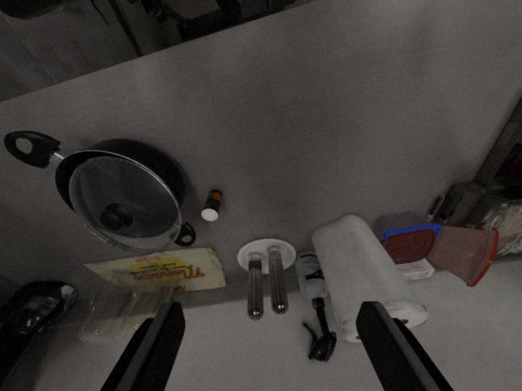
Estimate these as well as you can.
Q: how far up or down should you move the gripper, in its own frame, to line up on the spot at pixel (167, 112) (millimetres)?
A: Up 101 mm
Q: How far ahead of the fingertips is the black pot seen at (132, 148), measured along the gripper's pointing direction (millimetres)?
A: Approximately 299 mm
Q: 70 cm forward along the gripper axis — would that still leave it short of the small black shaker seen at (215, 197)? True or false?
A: False
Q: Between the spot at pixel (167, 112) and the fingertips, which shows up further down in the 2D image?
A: The fingertips
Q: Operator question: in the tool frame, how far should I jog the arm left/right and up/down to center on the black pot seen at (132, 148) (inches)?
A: Left 10.6 in, up 1.2 in
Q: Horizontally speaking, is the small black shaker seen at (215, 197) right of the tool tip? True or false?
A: False
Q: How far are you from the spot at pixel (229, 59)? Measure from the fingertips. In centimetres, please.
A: Approximately 39.6 cm
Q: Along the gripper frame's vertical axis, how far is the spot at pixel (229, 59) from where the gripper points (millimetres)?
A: Up 190 mm
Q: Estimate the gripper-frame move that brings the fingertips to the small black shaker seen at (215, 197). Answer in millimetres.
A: Left 128 mm, down 108 mm, forward 363 mm
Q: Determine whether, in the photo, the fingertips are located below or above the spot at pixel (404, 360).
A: Above
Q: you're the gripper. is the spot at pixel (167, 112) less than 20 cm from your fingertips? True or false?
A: False
